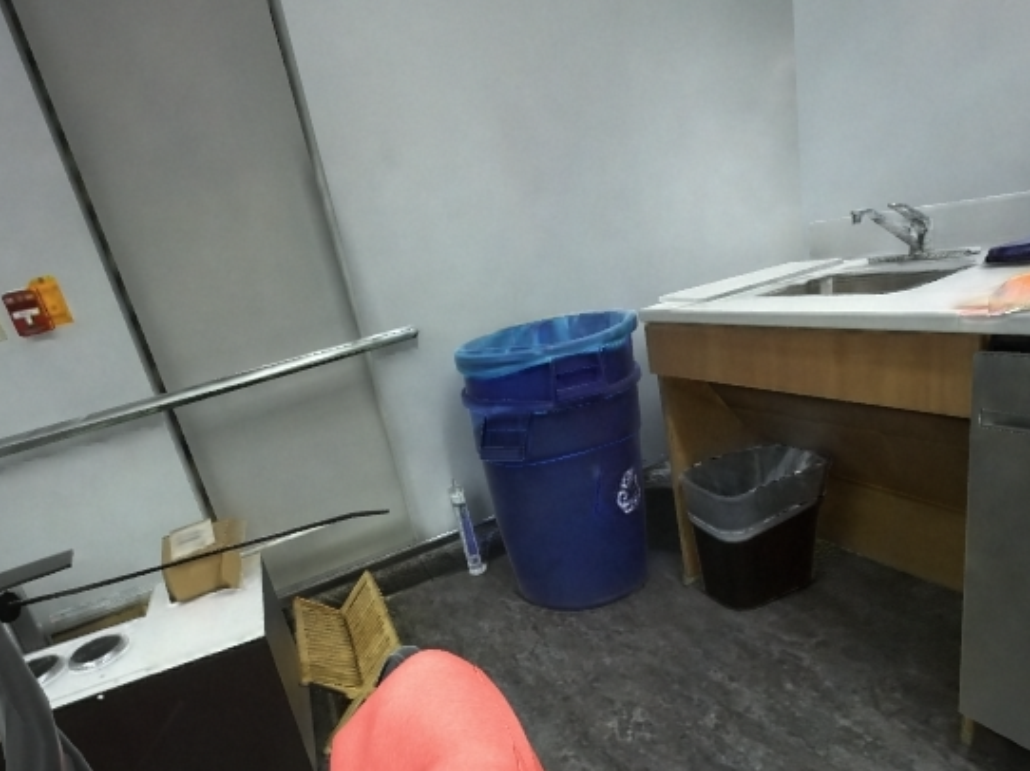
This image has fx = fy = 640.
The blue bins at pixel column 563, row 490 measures 1.6 feet across.
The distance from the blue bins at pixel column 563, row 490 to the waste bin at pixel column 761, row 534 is 1.8 feet.
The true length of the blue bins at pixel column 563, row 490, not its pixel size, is 3.3 feet.
